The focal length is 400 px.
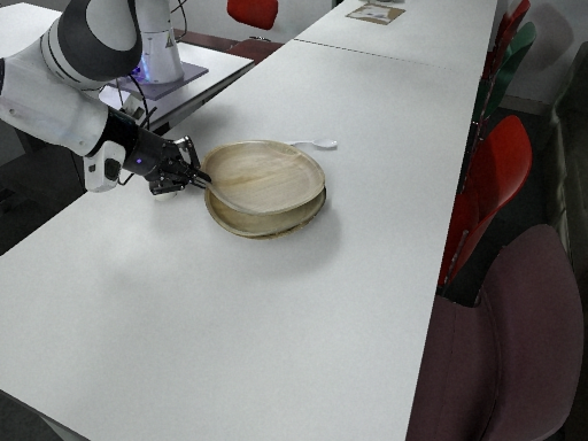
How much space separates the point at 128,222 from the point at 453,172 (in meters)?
0.76

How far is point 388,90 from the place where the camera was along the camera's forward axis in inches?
51.66

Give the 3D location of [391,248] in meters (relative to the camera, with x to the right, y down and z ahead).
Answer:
(0.190, 0.055, 0.779)

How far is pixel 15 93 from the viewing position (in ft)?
1.63

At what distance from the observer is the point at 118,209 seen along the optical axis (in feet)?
2.73

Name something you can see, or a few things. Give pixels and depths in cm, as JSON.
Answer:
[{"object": "brown card", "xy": [384, 14], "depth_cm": 193.3}, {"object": "light brown plate", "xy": [276, 169], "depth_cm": 86.8}, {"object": "red chair", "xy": [482, 195], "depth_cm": 126.4}]

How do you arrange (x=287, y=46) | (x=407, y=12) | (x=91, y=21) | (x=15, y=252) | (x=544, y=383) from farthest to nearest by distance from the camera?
(x=407, y=12), (x=287, y=46), (x=15, y=252), (x=544, y=383), (x=91, y=21)

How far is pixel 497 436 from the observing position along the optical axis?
2.030 ft

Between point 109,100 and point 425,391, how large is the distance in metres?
1.12

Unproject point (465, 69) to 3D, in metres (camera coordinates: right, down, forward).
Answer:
(0.637, -0.561, 1.475)

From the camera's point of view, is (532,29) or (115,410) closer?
(115,410)

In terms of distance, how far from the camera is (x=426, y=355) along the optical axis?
37.60 inches

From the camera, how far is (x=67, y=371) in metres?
0.57

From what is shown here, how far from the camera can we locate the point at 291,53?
4.983 feet

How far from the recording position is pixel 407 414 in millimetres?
548

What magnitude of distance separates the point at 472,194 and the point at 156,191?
3.429 ft

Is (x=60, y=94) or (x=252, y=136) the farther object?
(x=252, y=136)

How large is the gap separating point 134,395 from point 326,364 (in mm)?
275
